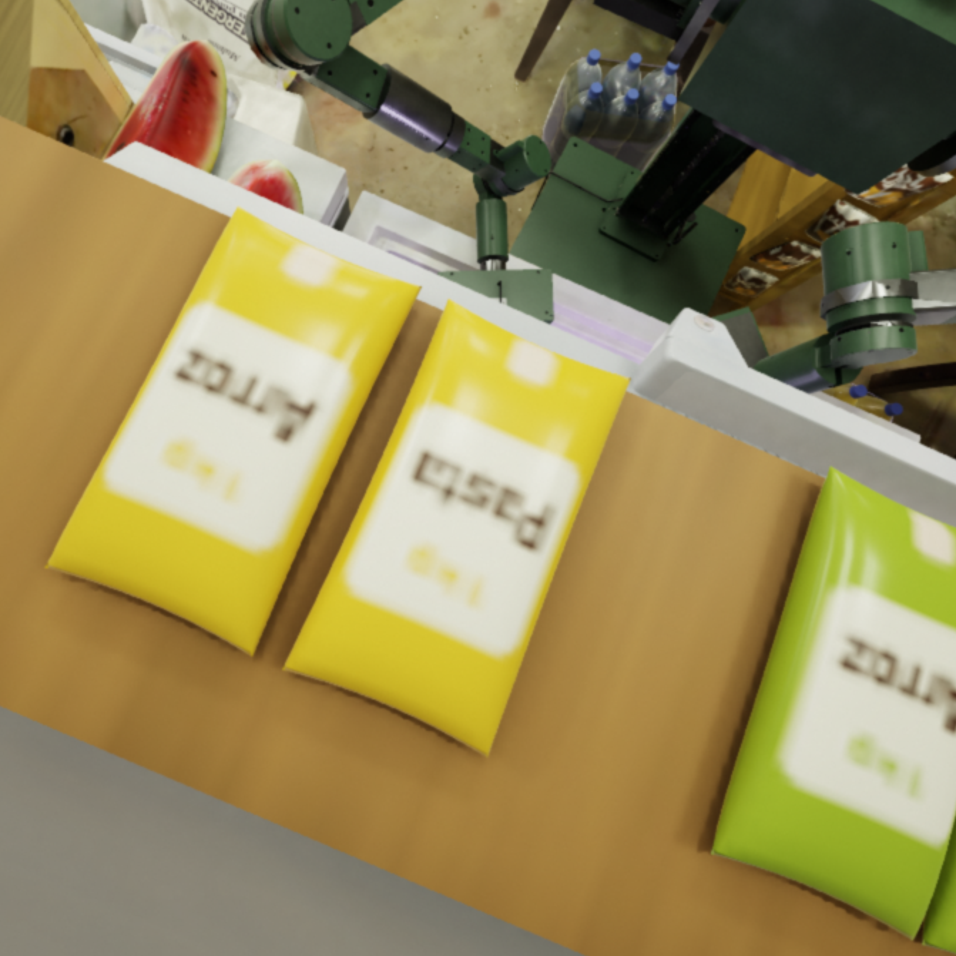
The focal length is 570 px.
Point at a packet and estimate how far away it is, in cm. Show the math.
Location: (878, 744)
Endpoints: (815, 888), (930, 517)
Size in the image = sqrt((930 - 815)^2 + (888 - 517)^2) = 388 px
Physical size ≈ 18.4 cm
Distance = focal length * physical size / size in the image = 570 * 18.4 / 388 = 27.0 cm
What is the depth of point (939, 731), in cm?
26.5
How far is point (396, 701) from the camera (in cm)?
26.0
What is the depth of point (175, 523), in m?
0.254
